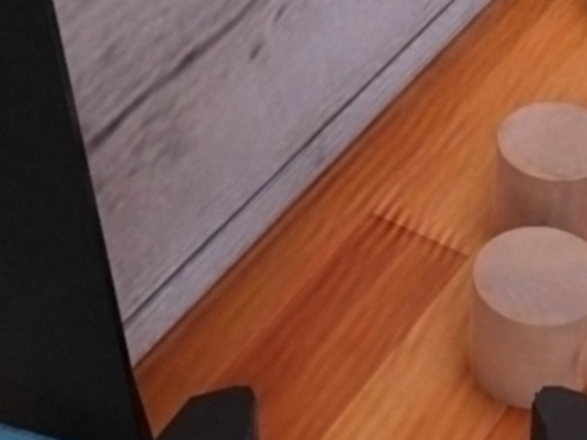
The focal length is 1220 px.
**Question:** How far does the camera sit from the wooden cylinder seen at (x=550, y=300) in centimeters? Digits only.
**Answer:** 25.7

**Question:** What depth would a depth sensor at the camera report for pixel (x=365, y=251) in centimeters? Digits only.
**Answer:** 31.2

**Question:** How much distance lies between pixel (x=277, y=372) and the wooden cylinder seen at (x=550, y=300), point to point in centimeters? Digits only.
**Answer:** 6.8

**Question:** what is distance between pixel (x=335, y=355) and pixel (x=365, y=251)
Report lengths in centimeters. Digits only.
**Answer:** 3.4

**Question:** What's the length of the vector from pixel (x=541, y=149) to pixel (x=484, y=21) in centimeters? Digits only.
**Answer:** 9.8

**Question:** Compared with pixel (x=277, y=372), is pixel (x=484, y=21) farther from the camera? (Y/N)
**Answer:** Y.

